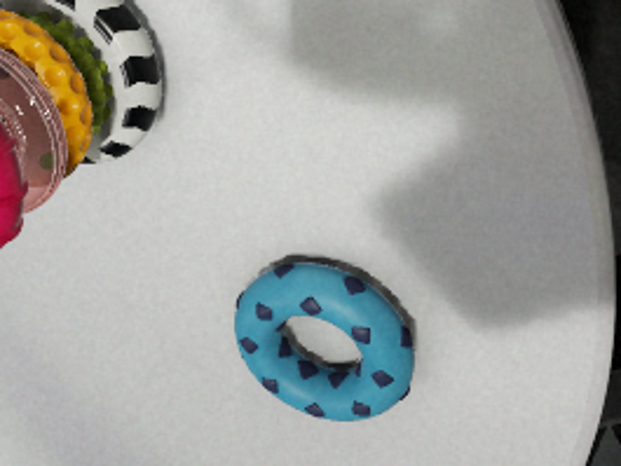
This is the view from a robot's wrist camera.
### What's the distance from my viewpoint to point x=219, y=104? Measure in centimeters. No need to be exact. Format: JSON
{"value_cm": 39}

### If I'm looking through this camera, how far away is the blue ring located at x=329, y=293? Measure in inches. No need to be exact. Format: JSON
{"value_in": 16}

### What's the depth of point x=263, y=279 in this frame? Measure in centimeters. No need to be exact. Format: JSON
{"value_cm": 42}

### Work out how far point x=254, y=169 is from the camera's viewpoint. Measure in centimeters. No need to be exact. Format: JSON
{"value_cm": 41}

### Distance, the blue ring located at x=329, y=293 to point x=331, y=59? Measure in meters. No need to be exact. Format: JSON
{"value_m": 0.12}

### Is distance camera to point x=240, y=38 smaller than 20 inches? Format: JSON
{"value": true}

